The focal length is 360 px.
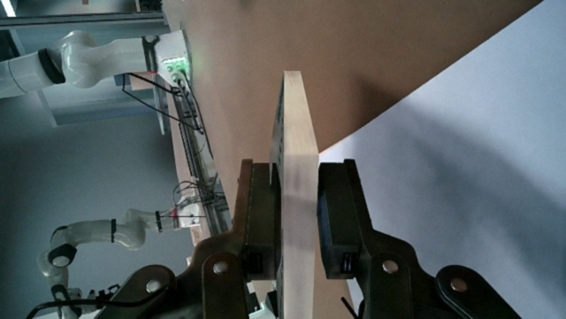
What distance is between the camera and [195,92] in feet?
4.215

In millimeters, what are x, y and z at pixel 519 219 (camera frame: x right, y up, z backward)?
(122, -31, -188)

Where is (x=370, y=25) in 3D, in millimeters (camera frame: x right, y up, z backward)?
(68, 104, -282)

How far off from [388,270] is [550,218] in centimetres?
11.7

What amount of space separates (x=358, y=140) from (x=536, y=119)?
0.158 meters

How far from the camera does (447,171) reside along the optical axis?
0.751 feet

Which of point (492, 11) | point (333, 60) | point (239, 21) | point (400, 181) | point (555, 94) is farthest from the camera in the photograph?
point (239, 21)

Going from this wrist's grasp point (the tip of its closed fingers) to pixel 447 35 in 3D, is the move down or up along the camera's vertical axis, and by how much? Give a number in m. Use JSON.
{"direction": "up", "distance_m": 0.083}

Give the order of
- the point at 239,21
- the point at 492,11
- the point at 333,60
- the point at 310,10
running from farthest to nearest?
the point at 239,21, the point at 310,10, the point at 333,60, the point at 492,11

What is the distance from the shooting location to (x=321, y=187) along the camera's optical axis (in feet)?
0.474

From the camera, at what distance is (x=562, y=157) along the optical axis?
162 mm

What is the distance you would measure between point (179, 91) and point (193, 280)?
130.0 centimetres

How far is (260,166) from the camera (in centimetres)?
15.4

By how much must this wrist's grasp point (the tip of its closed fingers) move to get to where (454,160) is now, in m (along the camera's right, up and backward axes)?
(0.098, 0.008, -0.060)

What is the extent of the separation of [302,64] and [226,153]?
0.555 metres

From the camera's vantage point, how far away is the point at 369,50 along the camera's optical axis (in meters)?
0.290

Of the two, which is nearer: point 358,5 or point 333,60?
point 358,5

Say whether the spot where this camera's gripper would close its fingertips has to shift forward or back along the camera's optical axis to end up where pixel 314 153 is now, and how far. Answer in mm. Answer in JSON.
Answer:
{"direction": "back", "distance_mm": 26}

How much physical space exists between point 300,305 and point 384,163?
0.520ft

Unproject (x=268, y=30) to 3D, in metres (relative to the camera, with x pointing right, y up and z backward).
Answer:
(-0.020, 0.175, -0.493)

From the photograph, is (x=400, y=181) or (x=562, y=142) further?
(x=400, y=181)

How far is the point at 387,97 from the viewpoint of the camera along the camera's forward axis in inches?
10.96

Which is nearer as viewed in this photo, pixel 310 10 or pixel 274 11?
pixel 310 10

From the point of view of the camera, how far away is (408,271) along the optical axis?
107 mm

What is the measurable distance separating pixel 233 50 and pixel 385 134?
1.551ft

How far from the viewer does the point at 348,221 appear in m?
0.128

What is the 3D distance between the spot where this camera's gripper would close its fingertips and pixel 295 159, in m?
0.028
